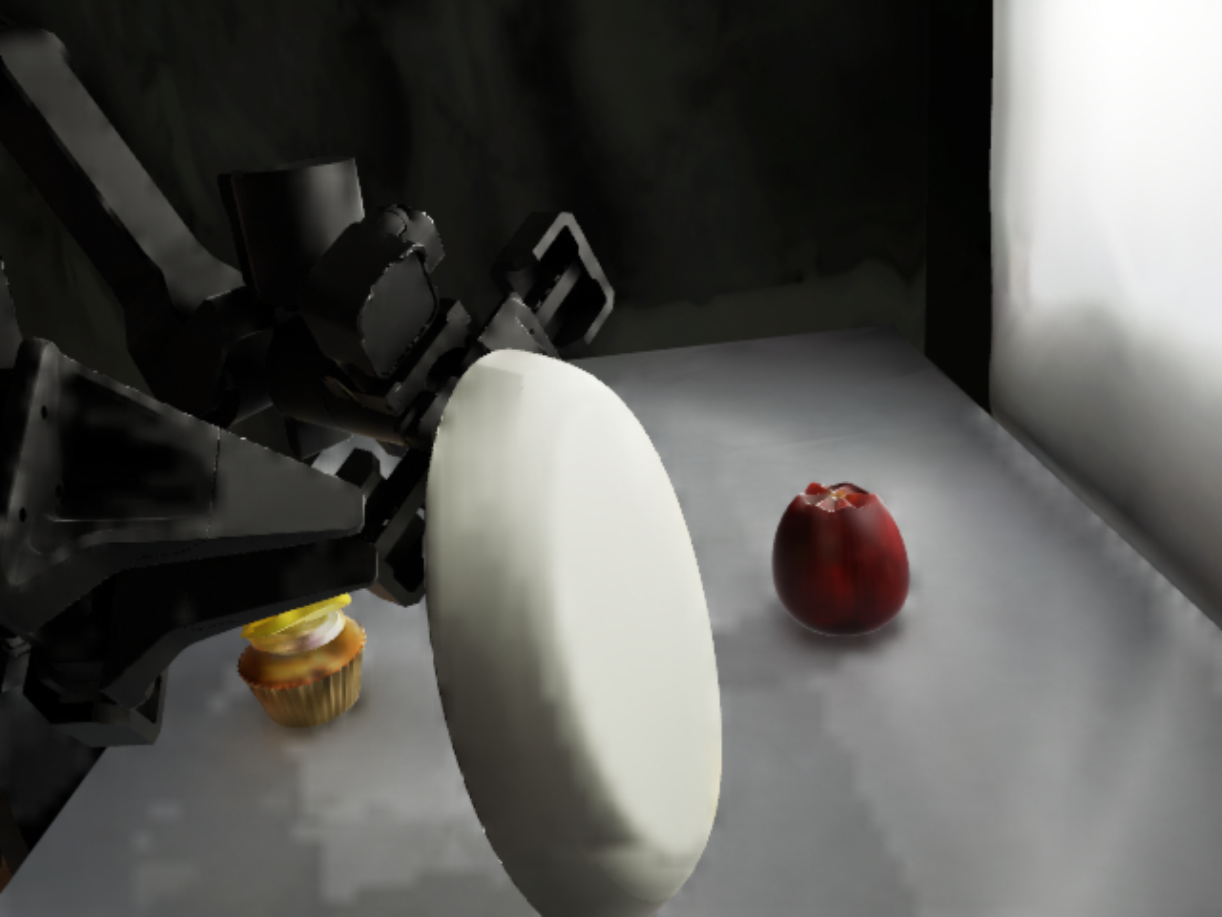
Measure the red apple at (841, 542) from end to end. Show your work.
Real span ≈ 8.4 cm
Edges: (841, 483), (841, 636)
Span in pixels = 636 - 483 = 153 px
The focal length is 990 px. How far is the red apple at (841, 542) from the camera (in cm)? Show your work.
Distance from the camera = focal length * real span / span in pixels = 990 * 8.4 / 153 = 54.4 cm
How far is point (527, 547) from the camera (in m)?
0.263
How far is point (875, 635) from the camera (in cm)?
55.0
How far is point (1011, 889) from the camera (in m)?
0.381
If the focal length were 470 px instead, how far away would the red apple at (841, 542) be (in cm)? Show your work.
Distance from the camera = focal length * real span / span in pixels = 470 * 8.4 / 153 = 25.8 cm
